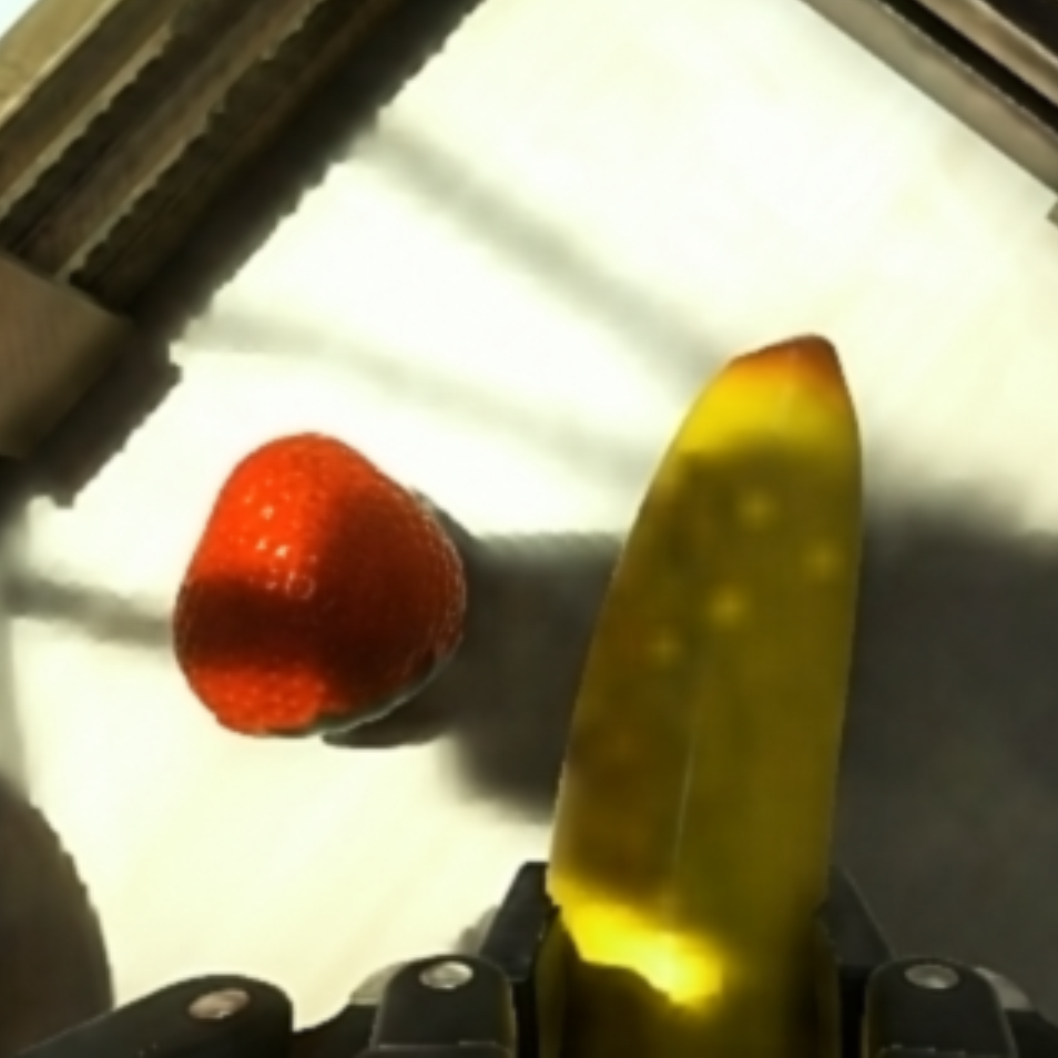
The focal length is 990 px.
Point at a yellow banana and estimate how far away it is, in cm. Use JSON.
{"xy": [657, 933], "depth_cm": 10.8}
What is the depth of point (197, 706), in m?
0.169
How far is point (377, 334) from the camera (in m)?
0.178
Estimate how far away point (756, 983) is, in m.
0.109
